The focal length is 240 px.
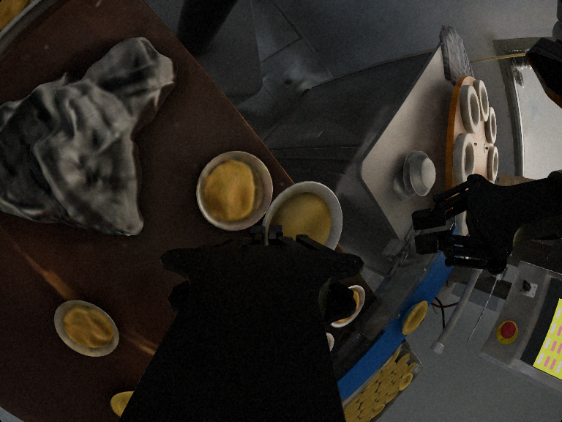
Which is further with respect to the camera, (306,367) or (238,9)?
(238,9)

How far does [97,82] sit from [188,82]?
0.277 ft

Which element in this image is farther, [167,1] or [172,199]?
[167,1]

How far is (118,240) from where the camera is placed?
0.617ft

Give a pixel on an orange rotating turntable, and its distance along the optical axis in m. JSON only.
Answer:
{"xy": [468, 141], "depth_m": 0.344}

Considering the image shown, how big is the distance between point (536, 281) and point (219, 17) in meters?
1.031

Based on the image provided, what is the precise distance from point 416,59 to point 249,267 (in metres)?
0.759

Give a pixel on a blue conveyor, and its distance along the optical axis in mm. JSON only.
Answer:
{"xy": [365, 368], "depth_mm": 368}

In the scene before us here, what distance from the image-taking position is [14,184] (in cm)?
10.1

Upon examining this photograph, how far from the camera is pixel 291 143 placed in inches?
26.80

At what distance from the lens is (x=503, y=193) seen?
139 millimetres

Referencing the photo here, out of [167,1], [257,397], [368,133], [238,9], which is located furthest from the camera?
[238,9]

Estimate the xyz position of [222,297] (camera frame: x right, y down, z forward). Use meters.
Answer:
(-0.018, 0.027, 0.071)

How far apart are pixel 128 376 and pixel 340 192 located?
544 mm

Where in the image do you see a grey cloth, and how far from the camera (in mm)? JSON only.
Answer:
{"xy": [86, 156], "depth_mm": 141}

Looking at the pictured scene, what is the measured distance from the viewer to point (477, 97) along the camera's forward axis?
0.360 meters

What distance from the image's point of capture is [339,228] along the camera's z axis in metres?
0.199

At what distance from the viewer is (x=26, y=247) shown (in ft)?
0.452

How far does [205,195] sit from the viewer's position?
211 mm

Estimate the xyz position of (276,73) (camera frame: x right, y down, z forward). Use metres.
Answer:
(-0.023, -0.668, 1.045)
